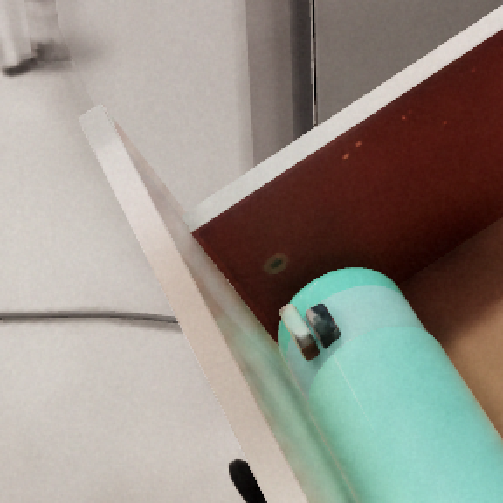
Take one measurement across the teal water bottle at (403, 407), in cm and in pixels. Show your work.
Real size ~ 6.3 cm
Opposite edges: (332, 454), (457, 372)
Size in pixels = sqrt((457 - 332)**2 + (454 - 372)**2) = 149 px
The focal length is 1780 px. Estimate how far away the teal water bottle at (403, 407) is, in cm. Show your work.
Distance from the camera = focal length * real size / size in pixels = 1780 * 6.3 / 149 = 75.3 cm
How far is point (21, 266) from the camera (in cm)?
153.1
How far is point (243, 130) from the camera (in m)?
1.27
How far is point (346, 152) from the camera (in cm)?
79.5
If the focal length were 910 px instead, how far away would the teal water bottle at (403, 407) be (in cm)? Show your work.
Distance from the camera = focal length * real size / size in pixels = 910 * 6.3 / 149 = 38.5 cm
